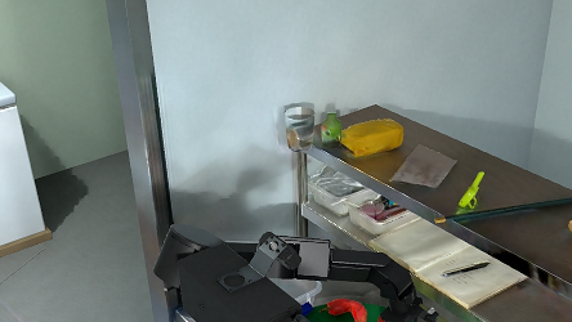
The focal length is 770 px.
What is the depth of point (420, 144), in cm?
218.4
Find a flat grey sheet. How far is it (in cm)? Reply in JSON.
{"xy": [421, 171], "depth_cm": 204.6}
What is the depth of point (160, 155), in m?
2.082
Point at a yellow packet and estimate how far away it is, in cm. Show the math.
Pixel: (363, 133)
Endpoints: (340, 145), (403, 129)
Apparent size = sqrt((403 - 340)**2 + (145 - 129)**2) = 65 px
Physical size ~ 17.8 cm
Distance from the camera = focal length * physical size / apparent size = 770 * 17.8 / 65 = 210.9 cm
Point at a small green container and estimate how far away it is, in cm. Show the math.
Pixel: (330, 128)
Endpoints: (331, 112), (331, 149)
Apparent size = 149 - 112 = 37 px
Physical size ~ 10.5 cm
Distance from the camera = focal length * physical size / apparent size = 770 * 10.5 / 37 = 218.5 cm
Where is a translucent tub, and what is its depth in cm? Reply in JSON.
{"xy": [340, 209], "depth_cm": 231.6}
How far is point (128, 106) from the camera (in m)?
2.048
